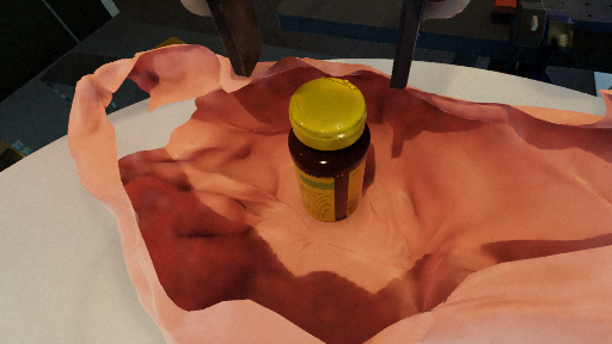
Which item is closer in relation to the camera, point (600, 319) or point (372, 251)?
point (600, 319)

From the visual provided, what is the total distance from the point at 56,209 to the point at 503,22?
21.67 inches

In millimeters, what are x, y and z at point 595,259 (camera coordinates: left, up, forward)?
(-58, -18, 56)

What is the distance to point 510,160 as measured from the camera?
13.6cm

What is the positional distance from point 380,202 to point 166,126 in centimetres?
23.4

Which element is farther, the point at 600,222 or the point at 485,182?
the point at 485,182

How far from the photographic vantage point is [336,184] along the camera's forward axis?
16.9cm

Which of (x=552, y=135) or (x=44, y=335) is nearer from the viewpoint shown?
(x=552, y=135)

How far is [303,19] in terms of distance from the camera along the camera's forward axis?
425 millimetres

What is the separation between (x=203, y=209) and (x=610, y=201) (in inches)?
8.02

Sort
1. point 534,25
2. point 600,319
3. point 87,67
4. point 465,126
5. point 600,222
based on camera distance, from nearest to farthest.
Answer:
point 600,319
point 600,222
point 465,126
point 534,25
point 87,67

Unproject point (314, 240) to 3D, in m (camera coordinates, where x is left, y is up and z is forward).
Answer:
(-0.007, -0.053, 0.217)

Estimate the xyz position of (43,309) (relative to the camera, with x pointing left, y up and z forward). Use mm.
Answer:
(198, -104, 211)

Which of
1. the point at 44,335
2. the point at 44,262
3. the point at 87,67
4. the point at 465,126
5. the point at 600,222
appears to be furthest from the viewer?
the point at 87,67

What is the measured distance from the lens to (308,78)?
0.185 m

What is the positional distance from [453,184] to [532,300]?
4.44 inches

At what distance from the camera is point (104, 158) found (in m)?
0.145

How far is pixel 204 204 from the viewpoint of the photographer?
0.190 metres

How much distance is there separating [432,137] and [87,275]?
10.91 inches

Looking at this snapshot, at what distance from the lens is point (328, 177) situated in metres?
0.160

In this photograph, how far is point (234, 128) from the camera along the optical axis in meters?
0.216

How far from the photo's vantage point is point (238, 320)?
0.087 m

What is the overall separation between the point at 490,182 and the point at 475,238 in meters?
0.031
